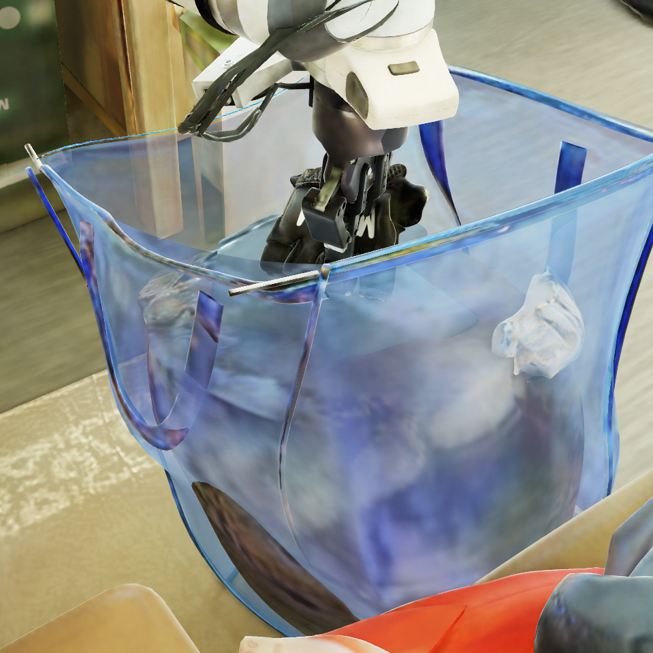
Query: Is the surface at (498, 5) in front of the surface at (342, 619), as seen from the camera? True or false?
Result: false
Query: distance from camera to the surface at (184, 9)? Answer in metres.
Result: 1.70 metres, roughly.
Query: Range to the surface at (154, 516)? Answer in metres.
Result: Around 1.32 metres.
